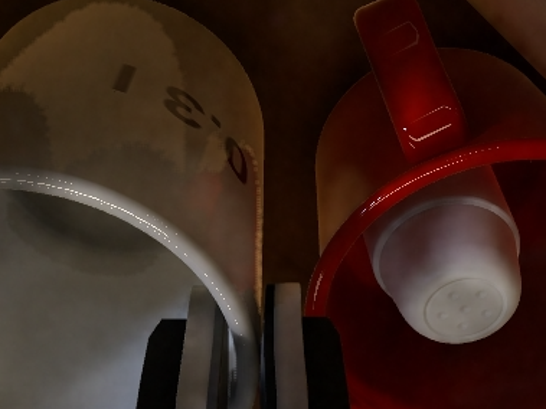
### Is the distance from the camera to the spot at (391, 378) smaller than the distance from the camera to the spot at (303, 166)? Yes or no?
yes

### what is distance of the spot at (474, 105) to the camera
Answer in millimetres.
179mm

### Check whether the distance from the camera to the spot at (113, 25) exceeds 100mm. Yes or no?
yes

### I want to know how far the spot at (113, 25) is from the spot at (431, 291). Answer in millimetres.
97mm

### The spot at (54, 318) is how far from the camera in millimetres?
198mm

